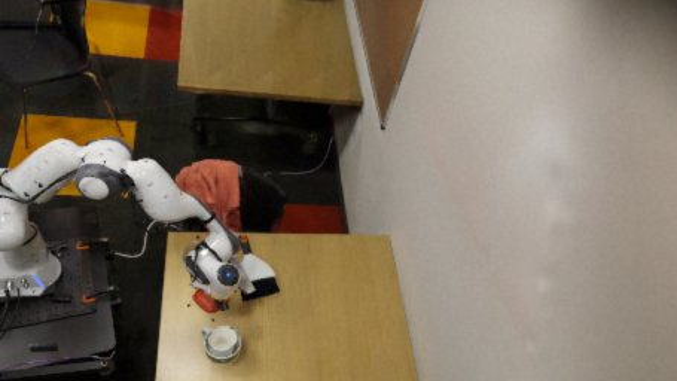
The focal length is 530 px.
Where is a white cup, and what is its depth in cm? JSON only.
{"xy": [228, 337], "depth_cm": 180.2}
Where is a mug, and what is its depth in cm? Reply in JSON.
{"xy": [237, 346], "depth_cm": 183.4}
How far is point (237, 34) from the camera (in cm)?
280.9
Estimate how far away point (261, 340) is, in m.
1.889
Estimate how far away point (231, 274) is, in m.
1.589
